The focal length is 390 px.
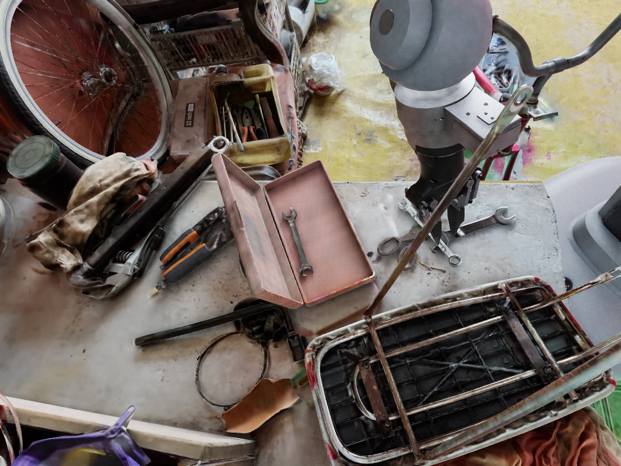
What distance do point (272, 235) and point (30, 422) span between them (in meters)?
0.38

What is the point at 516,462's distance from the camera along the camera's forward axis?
1.363ft

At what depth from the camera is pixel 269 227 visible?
0.65 meters

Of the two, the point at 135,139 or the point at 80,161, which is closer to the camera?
the point at 80,161

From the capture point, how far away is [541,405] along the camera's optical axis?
0.856 ft

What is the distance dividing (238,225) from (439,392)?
0.33 meters

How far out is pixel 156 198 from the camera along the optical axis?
706 millimetres

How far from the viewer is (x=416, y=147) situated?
1.359ft

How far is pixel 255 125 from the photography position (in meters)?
1.16

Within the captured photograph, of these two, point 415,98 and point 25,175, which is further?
point 25,175

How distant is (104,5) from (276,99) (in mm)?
504

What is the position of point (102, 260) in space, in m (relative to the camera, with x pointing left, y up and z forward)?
(0.351, -0.046, 0.661)

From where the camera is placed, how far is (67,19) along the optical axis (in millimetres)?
975

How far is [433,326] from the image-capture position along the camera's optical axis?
20.36 inches

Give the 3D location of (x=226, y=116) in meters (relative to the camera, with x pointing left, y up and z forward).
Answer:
(0.254, 0.351, 1.181)

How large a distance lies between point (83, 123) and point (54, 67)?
5.42 inches

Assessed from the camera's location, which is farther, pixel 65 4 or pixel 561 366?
pixel 65 4

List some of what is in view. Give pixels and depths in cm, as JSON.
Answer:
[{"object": "pink tool case", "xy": [296, 189], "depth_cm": 69.7}, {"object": "bicycle wheel", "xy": [18, 102], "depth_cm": 79.3}, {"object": "dirty beige rag", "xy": [52, 241], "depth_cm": 65.8}, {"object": "brown scrap", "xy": [279, 396], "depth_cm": 53.5}, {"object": "metal bike rack", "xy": [370, 402], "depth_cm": 45.8}]
